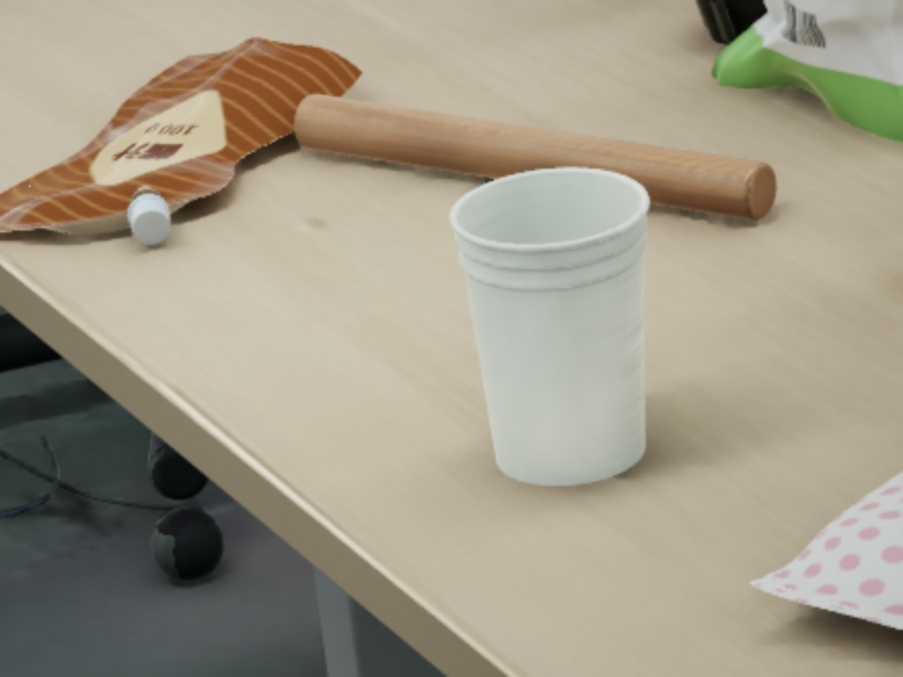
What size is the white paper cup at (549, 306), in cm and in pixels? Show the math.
Actual size ≈ 12.0 cm
Endpoints: (549, 168), (549, 485)
Apparent size = 485 - 168 = 317 px
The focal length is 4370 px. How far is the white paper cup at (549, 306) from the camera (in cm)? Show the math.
Depth = focal length · actual size / apparent size = 4370 · 12.0 / 317 = 165.4 cm
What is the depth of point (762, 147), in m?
1.92
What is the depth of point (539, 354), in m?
1.61
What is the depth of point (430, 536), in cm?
160.7
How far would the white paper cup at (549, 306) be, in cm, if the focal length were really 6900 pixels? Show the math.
Depth = focal length · actual size / apparent size = 6900 · 12.0 / 317 = 261.2 cm
